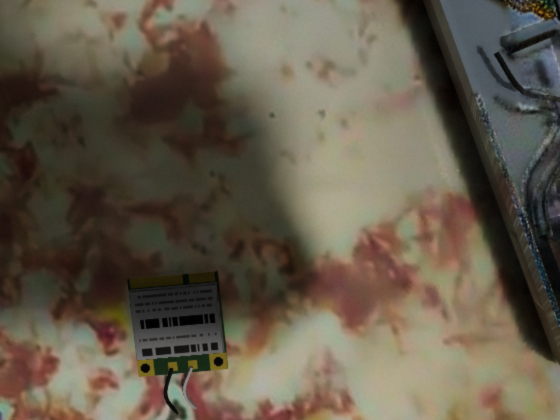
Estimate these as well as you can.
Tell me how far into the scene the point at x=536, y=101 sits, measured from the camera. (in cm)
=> About 14.2 centimeters.
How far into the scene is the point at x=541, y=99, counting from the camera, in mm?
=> It's 136 millimeters away.
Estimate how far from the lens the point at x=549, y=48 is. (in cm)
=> 14.0 centimeters from the camera.
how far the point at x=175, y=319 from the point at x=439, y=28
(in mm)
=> Approximately 114 millimeters.
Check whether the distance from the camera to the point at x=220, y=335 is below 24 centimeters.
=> yes
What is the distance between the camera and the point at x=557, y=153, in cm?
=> Approximately 14.4 centimeters.
